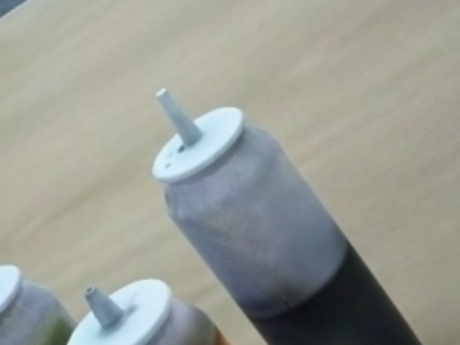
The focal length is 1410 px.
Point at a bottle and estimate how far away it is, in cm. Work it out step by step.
Location: (283, 255)
Endpoints: (265, 341), (368, 265)
Span in pixels = √((368 - 265)² + (341 - 265)²) = 128 px
Actual span ≈ 4.8 cm
Depth = focal length · actual span / span in pixels = 1410 · 4.8 / 128 = 52.9 cm
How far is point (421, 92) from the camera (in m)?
0.789
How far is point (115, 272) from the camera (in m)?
0.850
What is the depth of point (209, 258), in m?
0.517
